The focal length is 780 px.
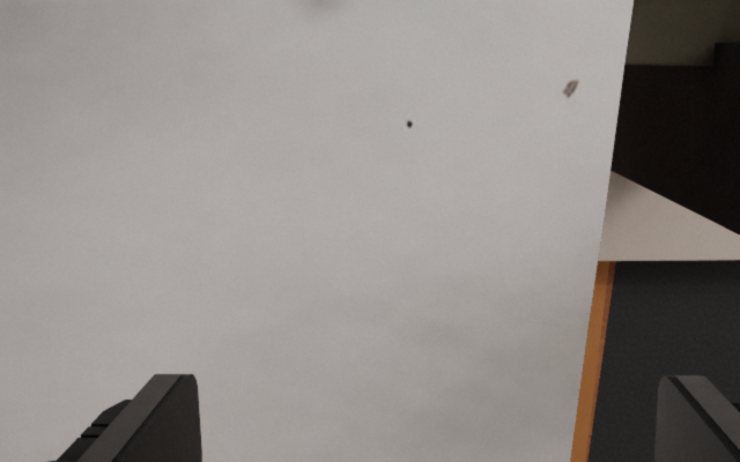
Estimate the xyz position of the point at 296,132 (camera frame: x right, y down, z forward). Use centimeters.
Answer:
(-4.5, -6.0, 47.2)

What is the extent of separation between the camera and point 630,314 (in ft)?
4.248

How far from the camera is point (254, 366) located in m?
0.506

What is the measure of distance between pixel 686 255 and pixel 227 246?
79.2cm

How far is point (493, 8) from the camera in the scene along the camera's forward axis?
0.454 m

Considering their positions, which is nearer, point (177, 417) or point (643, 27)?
point (177, 417)

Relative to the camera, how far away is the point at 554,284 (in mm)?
490

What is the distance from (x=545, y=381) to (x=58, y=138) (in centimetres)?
34.3

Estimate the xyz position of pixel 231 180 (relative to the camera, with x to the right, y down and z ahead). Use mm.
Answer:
(-85, -31, 480)

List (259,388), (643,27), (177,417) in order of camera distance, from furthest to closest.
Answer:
(643,27) → (259,388) → (177,417)

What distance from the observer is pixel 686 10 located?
2.001 feet

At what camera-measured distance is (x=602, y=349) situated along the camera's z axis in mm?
1310

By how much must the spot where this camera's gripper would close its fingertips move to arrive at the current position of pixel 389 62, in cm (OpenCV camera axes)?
(0.1, -13.5, 31.1)

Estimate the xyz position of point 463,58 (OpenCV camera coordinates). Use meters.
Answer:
(0.055, -0.102, 0.461)

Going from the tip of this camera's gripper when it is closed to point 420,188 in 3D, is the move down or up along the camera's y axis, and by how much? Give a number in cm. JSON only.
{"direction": "up", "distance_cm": 6.1}

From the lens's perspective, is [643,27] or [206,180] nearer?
[206,180]

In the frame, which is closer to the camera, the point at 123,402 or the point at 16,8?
the point at 123,402

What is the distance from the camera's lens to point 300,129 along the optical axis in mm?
472

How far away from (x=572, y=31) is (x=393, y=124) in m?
0.118

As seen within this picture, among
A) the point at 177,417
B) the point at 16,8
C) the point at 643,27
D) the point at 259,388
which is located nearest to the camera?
the point at 177,417

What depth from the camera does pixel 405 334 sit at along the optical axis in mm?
499

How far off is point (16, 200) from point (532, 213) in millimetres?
321

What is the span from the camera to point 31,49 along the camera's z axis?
0.465m

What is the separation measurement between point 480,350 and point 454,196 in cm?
10.2

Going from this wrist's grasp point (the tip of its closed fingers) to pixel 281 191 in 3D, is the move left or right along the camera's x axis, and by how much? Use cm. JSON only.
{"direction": "left", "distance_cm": 6.5}

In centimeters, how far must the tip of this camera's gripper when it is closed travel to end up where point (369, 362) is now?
35.6

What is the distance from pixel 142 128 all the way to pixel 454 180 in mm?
193
